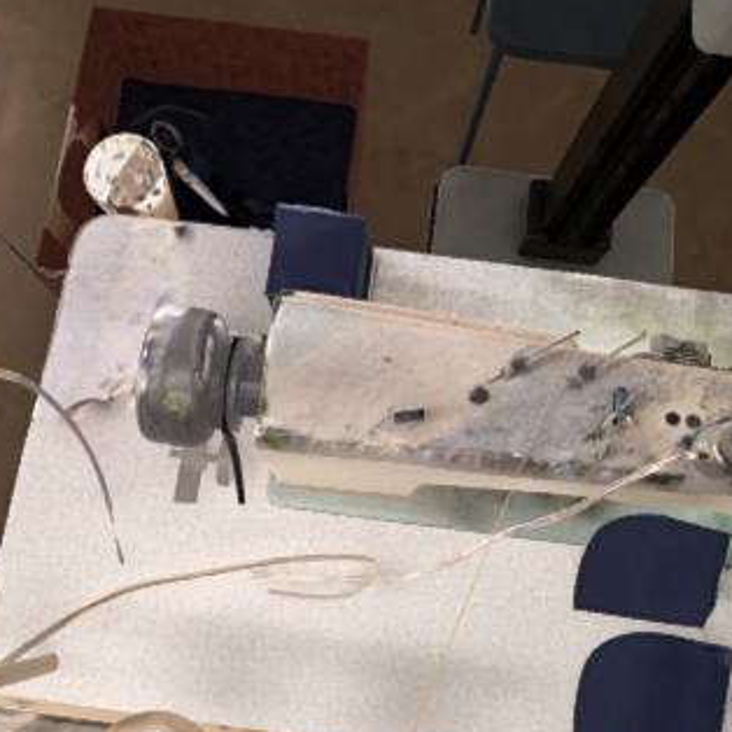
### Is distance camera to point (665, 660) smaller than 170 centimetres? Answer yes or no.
yes

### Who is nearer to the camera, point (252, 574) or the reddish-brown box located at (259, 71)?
point (252, 574)

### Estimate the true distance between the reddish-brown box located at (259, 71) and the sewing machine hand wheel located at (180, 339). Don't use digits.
sixty-four centimetres

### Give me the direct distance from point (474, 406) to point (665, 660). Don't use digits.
thirty-nine centimetres

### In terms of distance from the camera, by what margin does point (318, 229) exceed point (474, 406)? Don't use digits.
twenty centimetres

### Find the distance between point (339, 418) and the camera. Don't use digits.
fifty-three centimetres

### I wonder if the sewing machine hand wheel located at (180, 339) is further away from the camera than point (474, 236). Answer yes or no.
no

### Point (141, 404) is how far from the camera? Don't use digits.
fifty-five centimetres

